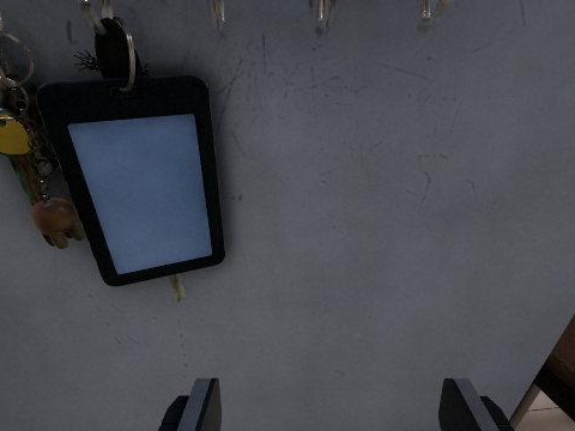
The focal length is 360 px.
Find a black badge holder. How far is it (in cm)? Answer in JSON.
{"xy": [121, 159], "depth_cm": 16.7}
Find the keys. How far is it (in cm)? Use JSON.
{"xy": [12, 132], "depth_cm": 15.3}
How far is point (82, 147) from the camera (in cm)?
15.8
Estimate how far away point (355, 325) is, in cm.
27.5
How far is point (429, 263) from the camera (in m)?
0.25
